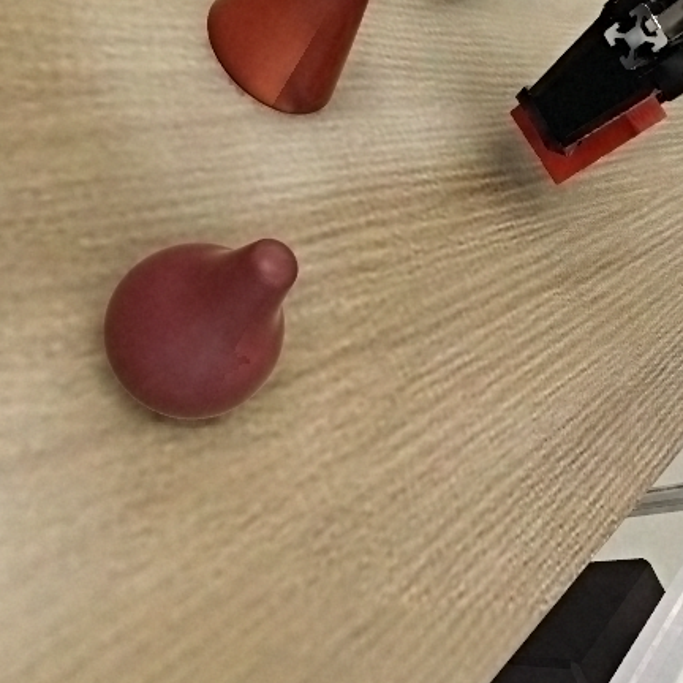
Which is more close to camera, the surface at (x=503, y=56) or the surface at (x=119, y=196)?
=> surface at (x=119, y=196)
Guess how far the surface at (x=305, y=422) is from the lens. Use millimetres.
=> 135
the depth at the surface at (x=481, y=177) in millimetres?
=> 207
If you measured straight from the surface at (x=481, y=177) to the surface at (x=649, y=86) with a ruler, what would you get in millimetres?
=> 59
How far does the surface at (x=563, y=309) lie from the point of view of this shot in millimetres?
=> 208
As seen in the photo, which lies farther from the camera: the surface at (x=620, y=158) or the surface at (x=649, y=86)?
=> surface at (x=620, y=158)
